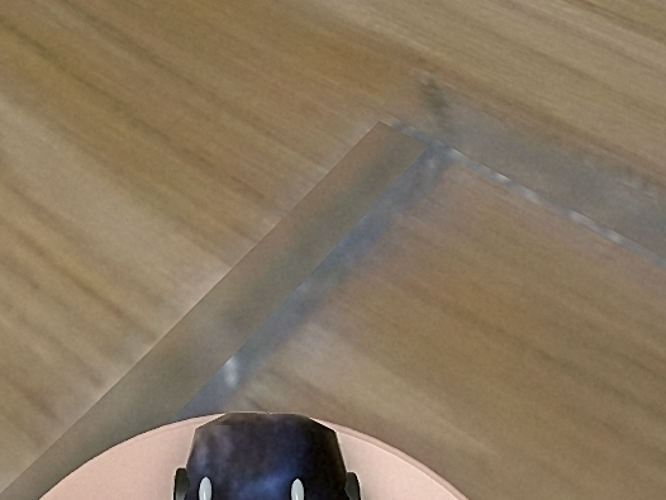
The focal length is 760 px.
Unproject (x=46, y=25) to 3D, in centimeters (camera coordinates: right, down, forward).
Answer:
(-8.3, -6.5, 21.1)

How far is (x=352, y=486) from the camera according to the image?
0.400 feet

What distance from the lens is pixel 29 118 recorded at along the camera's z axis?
0.616 ft

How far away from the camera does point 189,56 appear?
8.22 inches

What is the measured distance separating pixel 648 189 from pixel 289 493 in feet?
0.406

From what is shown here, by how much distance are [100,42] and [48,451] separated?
0.400ft

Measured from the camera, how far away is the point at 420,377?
0.507ft

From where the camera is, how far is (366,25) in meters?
0.225

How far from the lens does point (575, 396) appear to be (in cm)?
15.6

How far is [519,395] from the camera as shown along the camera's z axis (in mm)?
155

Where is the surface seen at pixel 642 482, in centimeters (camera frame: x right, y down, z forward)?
(5.6, 4.3, 14.7)

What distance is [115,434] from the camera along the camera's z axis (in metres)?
0.139

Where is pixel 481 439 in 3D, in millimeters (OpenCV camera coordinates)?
(28, 36, 148)

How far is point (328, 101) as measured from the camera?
7.98 inches

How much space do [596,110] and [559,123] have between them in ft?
0.041
